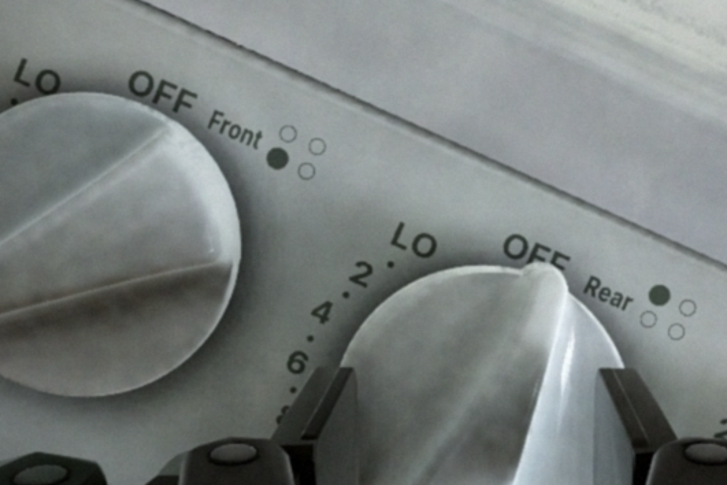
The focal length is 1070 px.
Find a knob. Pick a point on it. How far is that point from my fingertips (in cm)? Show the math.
Where the fingertips would meet: pixel (474, 430), depth ≈ 16.3 cm
Knob: pixel (117, 252), depth ≈ 16.1 cm
Forward = object depth − fingertip depth = 16.1 − 16.3 = -0.2 cm
Right of the fingertips ≈ -5.4 cm
Down from the fingertips ≈ -2.7 cm
Straight-line distance = √(forward² + right² + down²) = √((-0.2)² + (-5.4)² + (-2.7)²) = 6.0 cm
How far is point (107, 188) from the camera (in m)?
0.161
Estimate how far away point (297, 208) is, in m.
0.188
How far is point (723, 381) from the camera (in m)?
0.191
